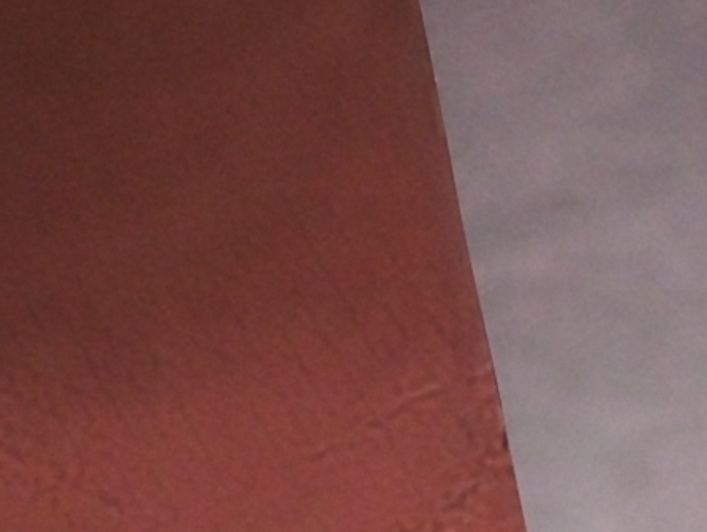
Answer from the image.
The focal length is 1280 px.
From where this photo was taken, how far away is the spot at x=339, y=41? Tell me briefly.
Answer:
The spot at x=339, y=41 sits about 23.4 cm away.
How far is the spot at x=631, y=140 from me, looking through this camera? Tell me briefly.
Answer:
I'd estimate 35.1 cm.
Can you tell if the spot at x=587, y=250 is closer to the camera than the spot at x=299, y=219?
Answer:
no
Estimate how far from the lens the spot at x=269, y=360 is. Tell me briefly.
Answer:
Looks like 24.5 cm.
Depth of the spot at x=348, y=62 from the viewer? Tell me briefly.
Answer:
Its depth is about 23.5 cm.
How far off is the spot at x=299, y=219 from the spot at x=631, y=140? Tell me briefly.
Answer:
Around 14.2 cm.
